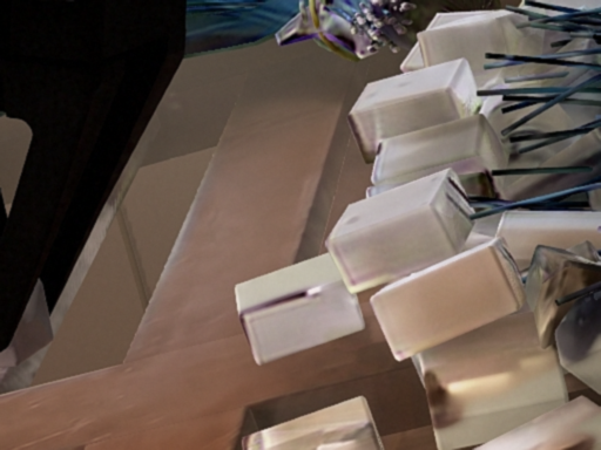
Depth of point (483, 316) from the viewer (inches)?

20.5in

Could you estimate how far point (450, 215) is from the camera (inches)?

22.8in

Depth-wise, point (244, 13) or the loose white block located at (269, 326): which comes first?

the loose white block located at (269, 326)

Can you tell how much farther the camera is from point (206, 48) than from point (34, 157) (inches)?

15.9in

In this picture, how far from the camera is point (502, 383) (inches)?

20.6in

